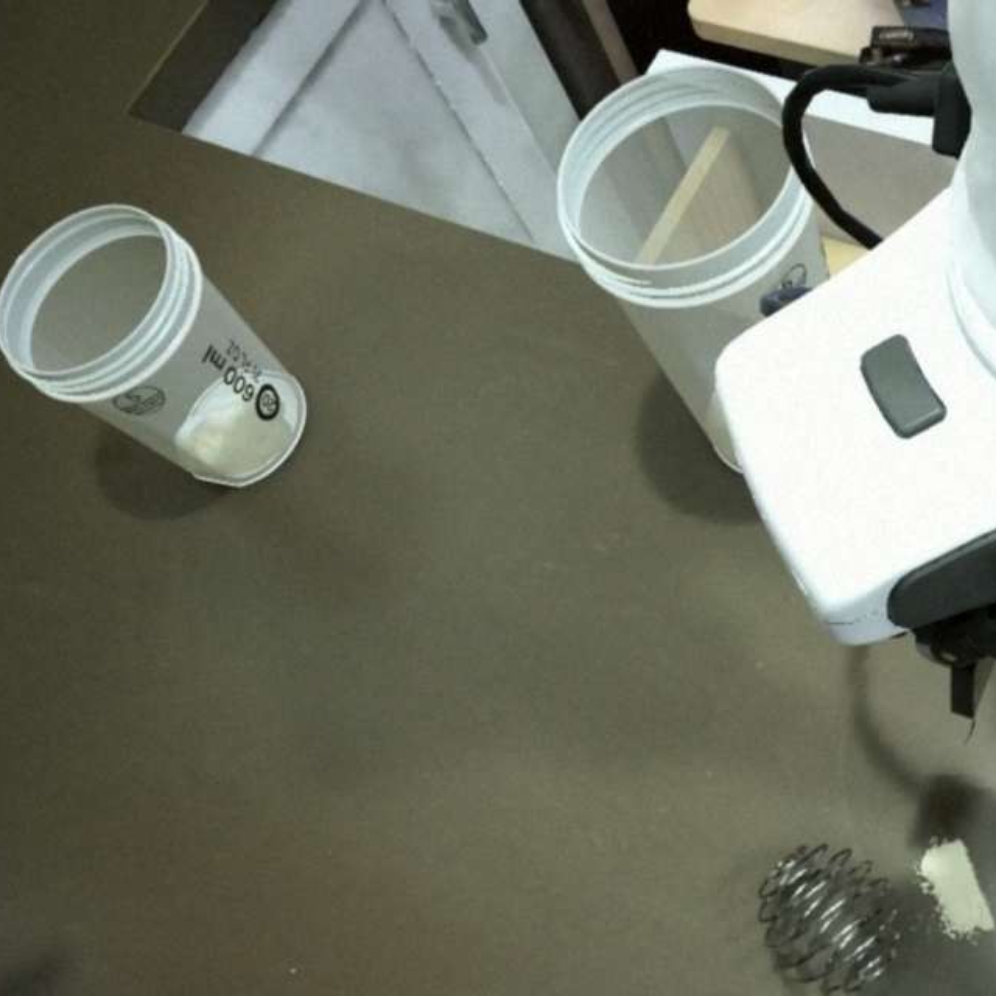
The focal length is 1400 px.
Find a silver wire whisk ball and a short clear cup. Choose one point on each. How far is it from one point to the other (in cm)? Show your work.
Silver wire whisk ball: at (780, 864), depth ≈ 53.1 cm
Short clear cup: at (97, 273), depth ≈ 66.3 cm
Offset across the image ≈ 40.1 cm
Depth offset = 66.3 - 53.1 = 13.2 cm
Straight-line distance = √(offset across the image² + depth offset²) = √(40.1² + 13.2²) = 42.2 cm
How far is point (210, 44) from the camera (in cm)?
89.7
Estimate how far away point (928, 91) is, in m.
0.34
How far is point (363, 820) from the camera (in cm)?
61.8
